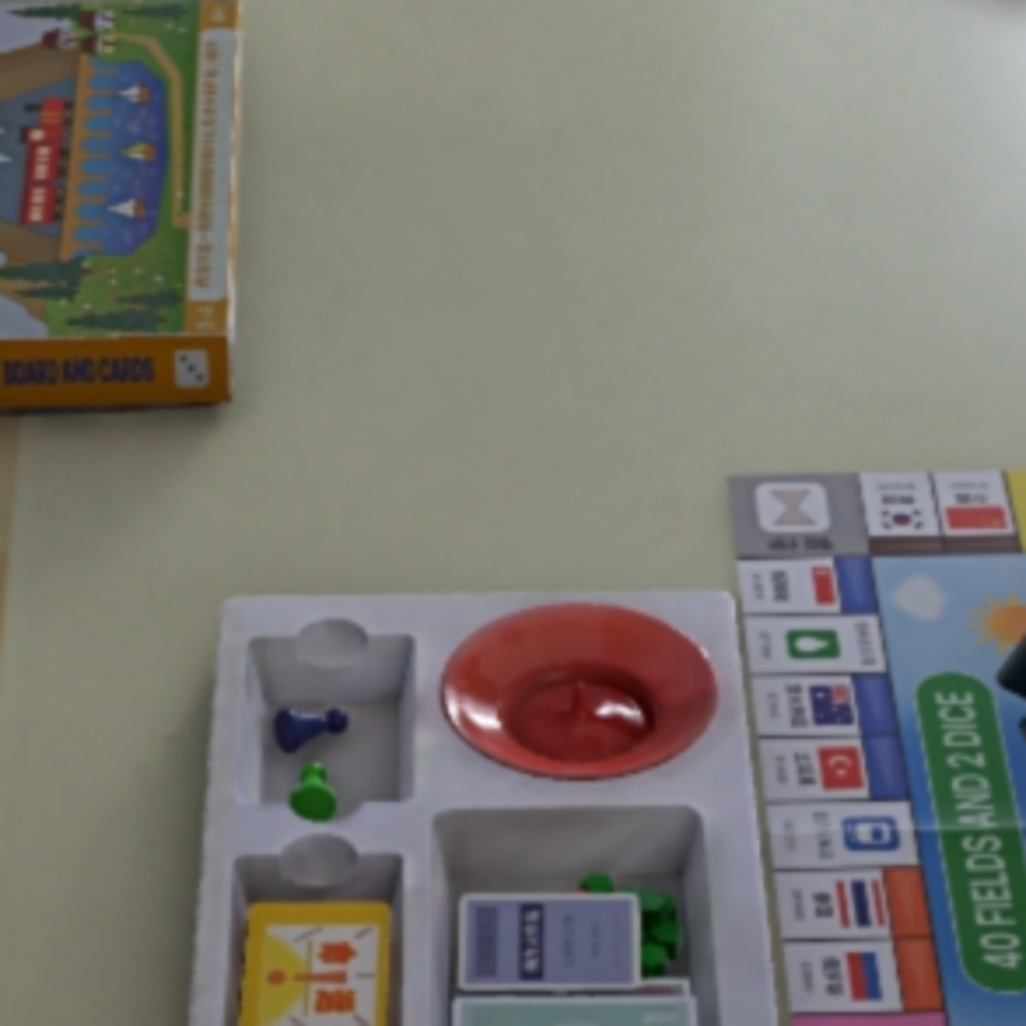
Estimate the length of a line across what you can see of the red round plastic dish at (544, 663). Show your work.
True span ≈ 10.2 cm
Edge pixels: (437, 691), (716, 691)
Span in the image = 716 − 437 = 279 px
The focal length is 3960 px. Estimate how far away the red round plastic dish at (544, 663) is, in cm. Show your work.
Depth = focal length × true span ÷ span in the image = 3960 × 10.2 ÷ 279 = 144.8 cm
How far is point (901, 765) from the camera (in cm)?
145.8
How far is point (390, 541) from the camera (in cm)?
157.0
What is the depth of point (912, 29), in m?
1.930
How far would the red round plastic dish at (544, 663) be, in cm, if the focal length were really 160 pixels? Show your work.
Depth = focal length × true span ÷ span in the image = 160 × 10.2 ÷ 279 = 5.8 cm
